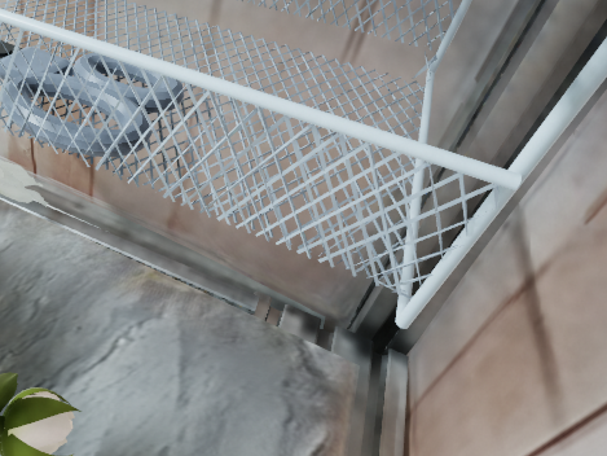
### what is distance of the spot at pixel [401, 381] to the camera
11.8 inches

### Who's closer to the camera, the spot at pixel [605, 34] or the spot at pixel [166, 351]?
The spot at pixel [605, 34]

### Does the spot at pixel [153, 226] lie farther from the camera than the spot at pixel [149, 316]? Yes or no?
Yes

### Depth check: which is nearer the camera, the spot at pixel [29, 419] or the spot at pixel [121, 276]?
The spot at pixel [29, 419]

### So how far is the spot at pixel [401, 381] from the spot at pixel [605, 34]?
7.6 inches

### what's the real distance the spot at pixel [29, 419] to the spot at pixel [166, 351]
3.3 inches

